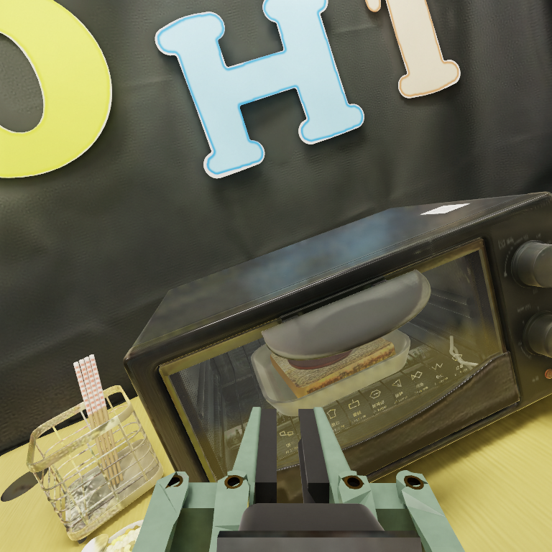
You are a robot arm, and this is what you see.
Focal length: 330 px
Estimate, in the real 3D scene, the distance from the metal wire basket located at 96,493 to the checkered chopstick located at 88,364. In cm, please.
My estimate is 15.2cm.
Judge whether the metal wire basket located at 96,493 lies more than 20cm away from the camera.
yes
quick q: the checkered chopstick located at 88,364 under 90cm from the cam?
yes
